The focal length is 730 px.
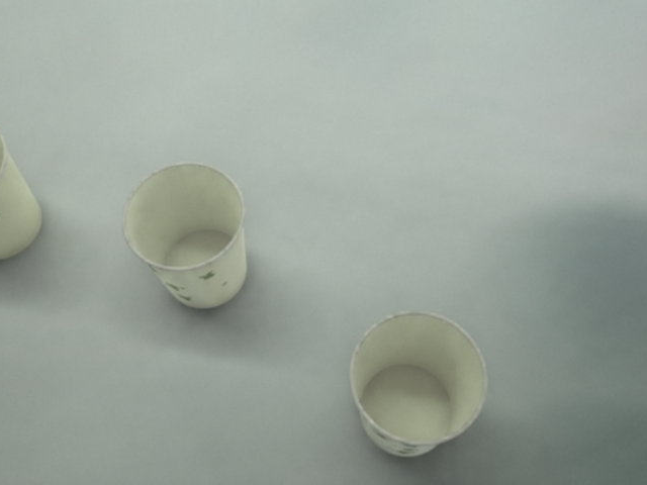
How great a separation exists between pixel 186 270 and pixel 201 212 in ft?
0.29

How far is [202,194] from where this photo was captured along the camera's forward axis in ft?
1.61

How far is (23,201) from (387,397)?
11.13 inches

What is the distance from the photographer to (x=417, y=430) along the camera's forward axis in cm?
46.5

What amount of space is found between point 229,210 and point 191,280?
0.203ft

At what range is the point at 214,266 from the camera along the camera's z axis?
0.45m

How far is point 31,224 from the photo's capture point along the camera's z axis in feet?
1.73

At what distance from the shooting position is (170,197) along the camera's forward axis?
48.6 centimetres

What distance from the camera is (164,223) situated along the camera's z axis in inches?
19.75

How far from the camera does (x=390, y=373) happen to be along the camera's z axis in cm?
48.2

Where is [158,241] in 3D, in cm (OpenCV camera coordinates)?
(-11.4, 0.0, 50.4)

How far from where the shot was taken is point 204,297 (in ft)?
1.60

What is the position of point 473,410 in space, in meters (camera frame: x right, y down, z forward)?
(0.082, 0.091, 0.399)

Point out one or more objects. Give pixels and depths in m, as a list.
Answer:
- white paper cup (437,379): 0.479 m

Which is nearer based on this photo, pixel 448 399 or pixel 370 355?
pixel 370 355

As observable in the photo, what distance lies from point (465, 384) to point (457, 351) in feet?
0.07

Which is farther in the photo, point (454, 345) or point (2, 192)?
point (2, 192)

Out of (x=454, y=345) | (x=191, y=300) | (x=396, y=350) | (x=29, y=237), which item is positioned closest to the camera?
(x=454, y=345)
